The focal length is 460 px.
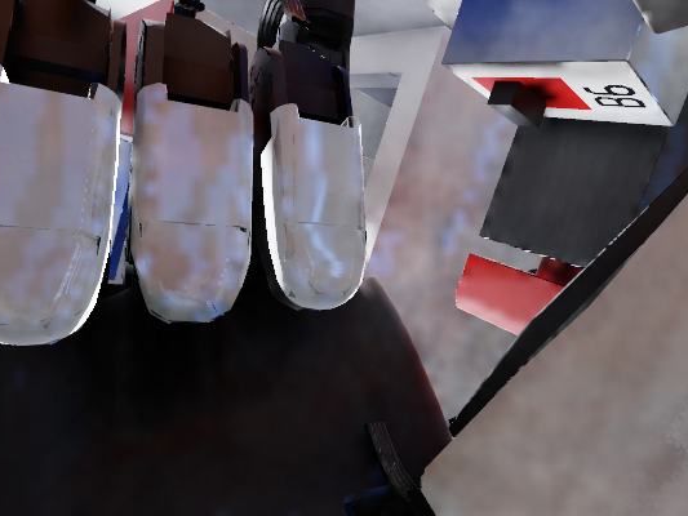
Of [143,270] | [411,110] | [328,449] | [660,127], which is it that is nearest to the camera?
[143,270]

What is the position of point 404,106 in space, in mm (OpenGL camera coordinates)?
(30, 75, -227)

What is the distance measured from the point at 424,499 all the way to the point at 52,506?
54 millimetres

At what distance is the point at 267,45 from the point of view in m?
0.106

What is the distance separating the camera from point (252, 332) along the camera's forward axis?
95mm

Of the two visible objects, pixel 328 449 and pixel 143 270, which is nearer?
pixel 143 270

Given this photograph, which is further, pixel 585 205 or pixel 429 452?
pixel 585 205

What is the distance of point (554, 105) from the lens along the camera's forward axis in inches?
4.72

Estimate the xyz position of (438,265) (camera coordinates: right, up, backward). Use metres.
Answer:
(0.054, -0.004, -0.263)

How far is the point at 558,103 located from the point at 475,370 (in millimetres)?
238

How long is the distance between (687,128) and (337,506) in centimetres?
12.5

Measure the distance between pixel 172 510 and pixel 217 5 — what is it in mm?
304

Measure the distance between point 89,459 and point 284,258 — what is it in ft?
0.133

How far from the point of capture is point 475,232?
10.82 inches

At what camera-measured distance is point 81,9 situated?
67mm

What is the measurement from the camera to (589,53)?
8.9cm

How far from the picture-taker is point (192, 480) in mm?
69

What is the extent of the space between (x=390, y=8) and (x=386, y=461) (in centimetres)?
20.6

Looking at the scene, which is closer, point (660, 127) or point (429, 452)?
point (429, 452)

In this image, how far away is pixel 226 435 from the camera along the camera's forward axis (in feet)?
0.252

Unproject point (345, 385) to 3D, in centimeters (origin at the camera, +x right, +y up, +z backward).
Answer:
(0.0, -2.5, -9.2)

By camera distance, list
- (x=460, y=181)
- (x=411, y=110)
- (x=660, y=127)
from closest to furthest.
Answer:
(x=660, y=127) < (x=411, y=110) < (x=460, y=181)

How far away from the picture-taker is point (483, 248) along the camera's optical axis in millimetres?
284
